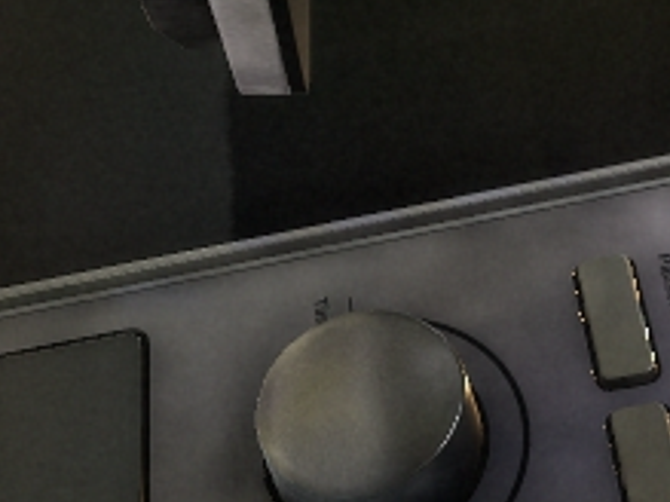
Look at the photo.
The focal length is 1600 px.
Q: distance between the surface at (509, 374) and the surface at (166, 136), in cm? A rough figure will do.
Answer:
8cm
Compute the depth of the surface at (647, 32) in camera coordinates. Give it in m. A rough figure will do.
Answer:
0.27m
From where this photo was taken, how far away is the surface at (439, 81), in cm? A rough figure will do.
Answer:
27cm
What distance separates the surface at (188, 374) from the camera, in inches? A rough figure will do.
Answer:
10in
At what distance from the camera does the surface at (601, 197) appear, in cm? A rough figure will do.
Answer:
25cm
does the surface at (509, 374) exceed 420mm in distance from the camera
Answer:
no
